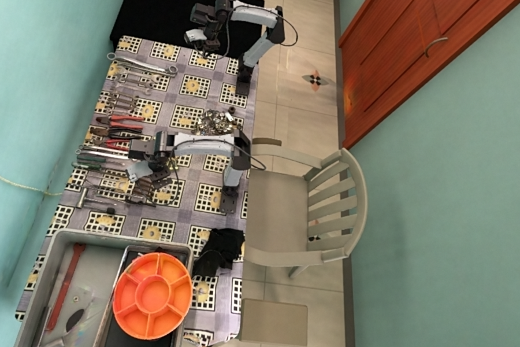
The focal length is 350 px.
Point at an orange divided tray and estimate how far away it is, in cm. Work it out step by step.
Location: (154, 290)
Endpoints: (120, 276), (184, 316)
Apparent size = √((184 - 120)² + (316 - 276)²) = 75 px
Actual size ≈ 23.8 cm
Depth = focal length · actual size / apparent size = 350 · 23.8 / 75 = 111.1 cm
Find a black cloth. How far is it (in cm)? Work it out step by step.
Location: (225, 251)
Endpoints: (207, 276), (233, 228)
Apparent size = √((233 - 207)² + (276 - 228)²) = 55 px
Actual size ≈ 21.1 cm
Depth = focal length · actual size / apparent size = 350 · 21.1 / 55 = 134.3 cm
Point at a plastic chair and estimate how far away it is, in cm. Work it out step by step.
Location: (281, 210)
Endpoints: (301, 271), (311, 155)
Apparent size = √((311 - 301)² + (271 - 155)²) = 116 px
Actual size ≈ 56.6 cm
Depth = focal length · actual size / apparent size = 350 · 56.6 / 116 = 170.8 cm
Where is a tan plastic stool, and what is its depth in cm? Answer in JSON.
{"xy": [275, 325], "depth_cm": 152.0}
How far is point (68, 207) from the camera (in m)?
1.33
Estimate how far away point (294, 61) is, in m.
2.83
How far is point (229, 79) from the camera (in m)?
1.78
